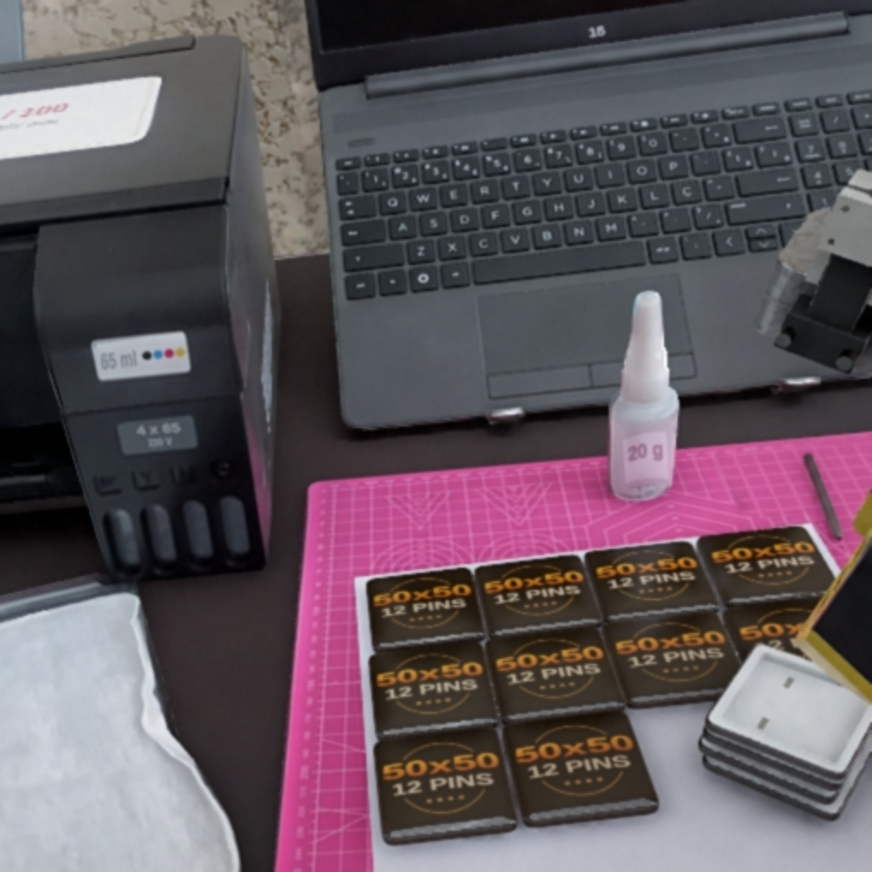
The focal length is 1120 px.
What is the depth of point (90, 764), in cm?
46.4
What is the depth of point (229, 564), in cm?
56.1
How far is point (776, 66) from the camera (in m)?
0.69
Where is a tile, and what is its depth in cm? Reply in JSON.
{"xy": [561, 761], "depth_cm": 42.8}
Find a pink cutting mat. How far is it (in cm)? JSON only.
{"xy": [706, 487], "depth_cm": 56.7}
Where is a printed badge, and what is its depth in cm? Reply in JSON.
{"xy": [568, 597], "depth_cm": 50.2}
